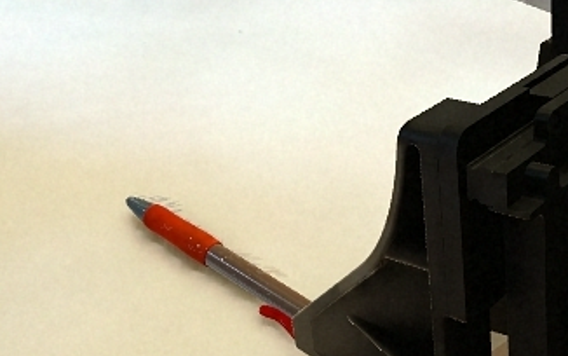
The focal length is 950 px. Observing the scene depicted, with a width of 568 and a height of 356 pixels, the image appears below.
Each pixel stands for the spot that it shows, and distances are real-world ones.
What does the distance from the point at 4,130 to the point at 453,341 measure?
0.989 feet

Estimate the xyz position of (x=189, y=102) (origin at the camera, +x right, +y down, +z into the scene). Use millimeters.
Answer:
(-50, -40, 499)

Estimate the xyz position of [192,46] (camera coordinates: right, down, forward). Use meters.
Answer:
(-0.054, -0.077, 0.556)

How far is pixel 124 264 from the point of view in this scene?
1.257 ft

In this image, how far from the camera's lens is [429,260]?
0.226 metres

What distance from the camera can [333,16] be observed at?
599mm

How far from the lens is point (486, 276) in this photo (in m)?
0.229

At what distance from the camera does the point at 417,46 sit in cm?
56.6

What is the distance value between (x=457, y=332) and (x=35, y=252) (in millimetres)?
210

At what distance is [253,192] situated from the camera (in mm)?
430

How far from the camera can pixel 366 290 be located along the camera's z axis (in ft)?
0.903

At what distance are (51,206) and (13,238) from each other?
0.085 ft

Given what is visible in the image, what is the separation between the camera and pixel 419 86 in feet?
1.715

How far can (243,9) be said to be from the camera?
0.604 meters

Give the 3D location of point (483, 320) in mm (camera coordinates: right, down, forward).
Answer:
(52, 37, 245)
